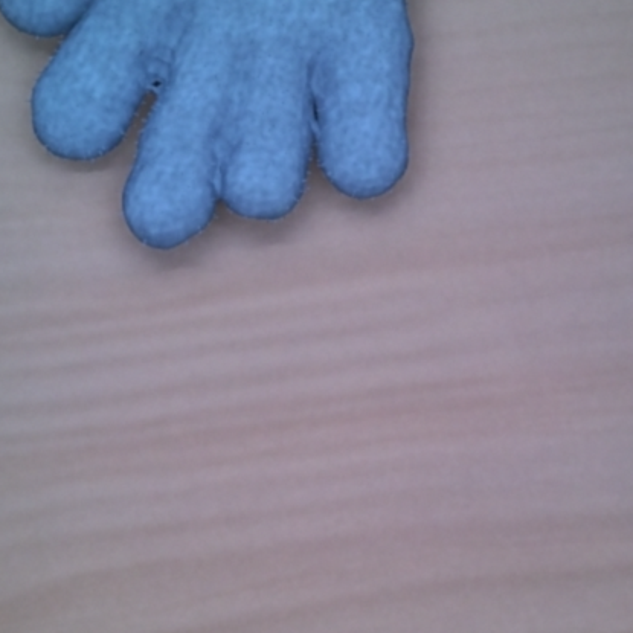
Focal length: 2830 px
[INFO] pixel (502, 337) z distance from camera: 548 mm
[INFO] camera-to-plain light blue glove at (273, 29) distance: 546 mm
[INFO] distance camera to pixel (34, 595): 537 mm
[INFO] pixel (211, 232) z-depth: 552 mm
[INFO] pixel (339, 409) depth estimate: 545 mm
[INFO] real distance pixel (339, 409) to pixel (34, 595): 68 mm
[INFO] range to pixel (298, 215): 553 mm
